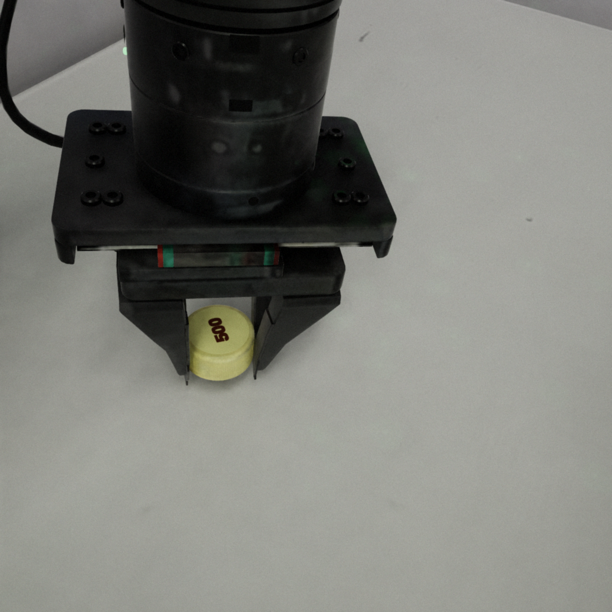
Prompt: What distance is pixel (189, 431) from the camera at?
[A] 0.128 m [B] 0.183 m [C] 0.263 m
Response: [C]

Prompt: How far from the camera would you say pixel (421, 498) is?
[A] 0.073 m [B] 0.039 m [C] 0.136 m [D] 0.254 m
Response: [D]

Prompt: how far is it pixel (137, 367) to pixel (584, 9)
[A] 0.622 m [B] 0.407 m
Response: [A]

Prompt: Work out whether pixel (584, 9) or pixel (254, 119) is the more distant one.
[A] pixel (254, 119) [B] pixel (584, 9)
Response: [B]

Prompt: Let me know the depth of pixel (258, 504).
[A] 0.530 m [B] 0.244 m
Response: [B]

